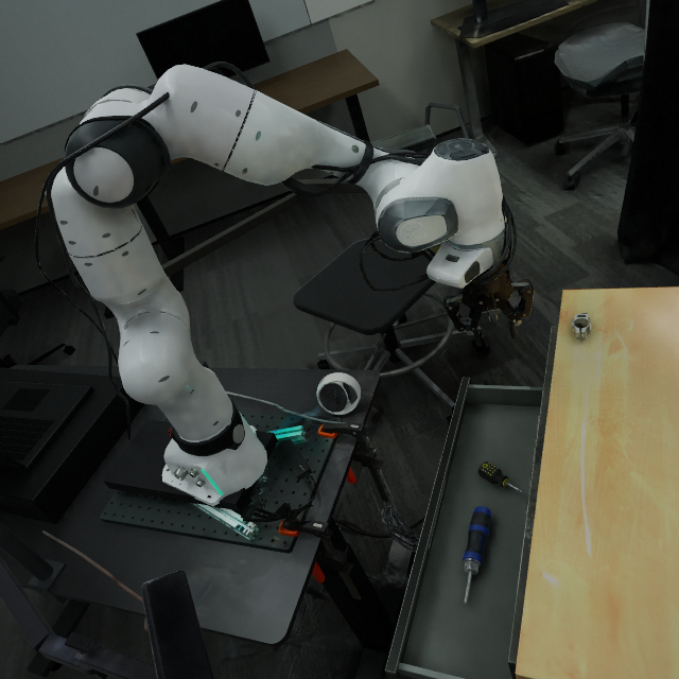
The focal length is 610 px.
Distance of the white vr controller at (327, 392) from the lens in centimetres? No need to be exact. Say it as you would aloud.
One hundred twenty-eight centimetres

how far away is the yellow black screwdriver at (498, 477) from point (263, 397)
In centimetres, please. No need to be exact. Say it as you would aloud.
Fifty-five centimetres

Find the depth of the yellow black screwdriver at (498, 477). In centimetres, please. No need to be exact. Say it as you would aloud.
One hundred nineteen centimetres

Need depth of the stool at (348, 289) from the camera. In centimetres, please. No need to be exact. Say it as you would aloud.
Two hundred seven centimetres

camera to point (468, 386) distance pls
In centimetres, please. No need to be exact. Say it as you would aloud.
One hundred thirty-five centimetres

